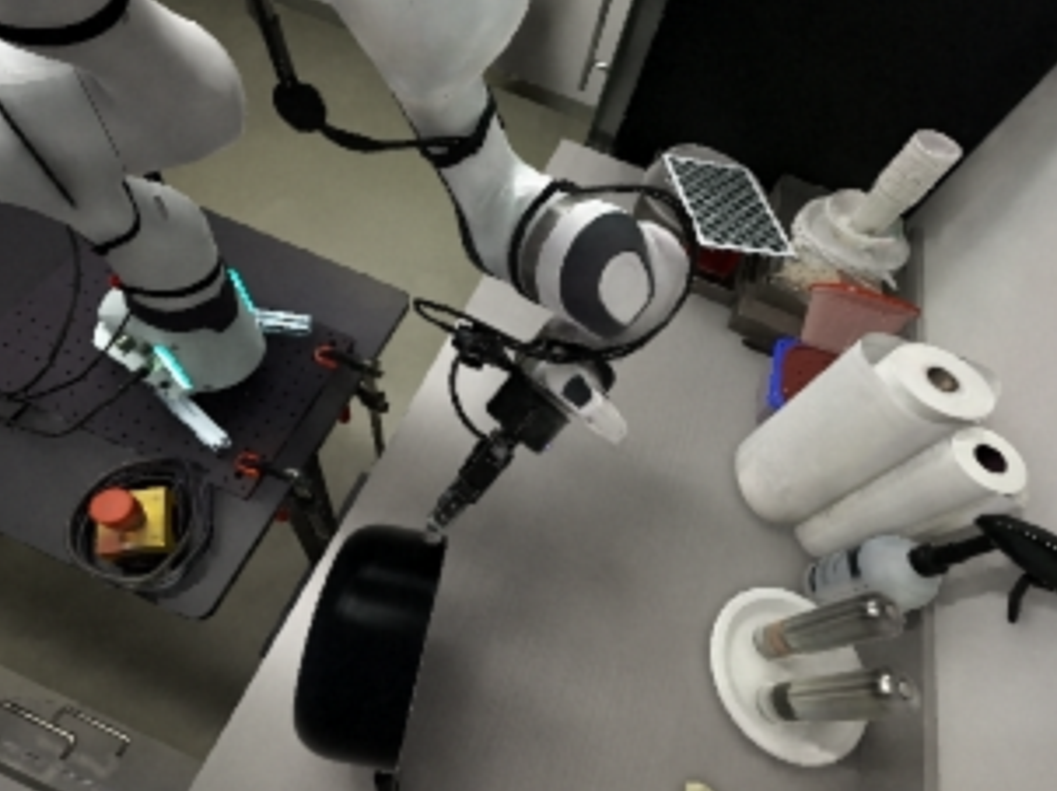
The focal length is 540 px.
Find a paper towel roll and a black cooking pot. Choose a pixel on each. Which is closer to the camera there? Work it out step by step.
Paper towel roll: pixel (845, 432), depth ~ 69.6 cm
Black cooking pot: pixel (372, 666), depth ~ 45.8 cm
Depths: 45.8 < 69.6
Answer: black cooking pot
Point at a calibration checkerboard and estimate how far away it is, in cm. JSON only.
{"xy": [733, 208], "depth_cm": 106.3}
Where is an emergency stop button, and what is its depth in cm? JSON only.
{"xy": [138, 530], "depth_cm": 62.8}
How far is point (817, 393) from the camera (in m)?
0.732
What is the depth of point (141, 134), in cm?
45.5
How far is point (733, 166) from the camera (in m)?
1.160
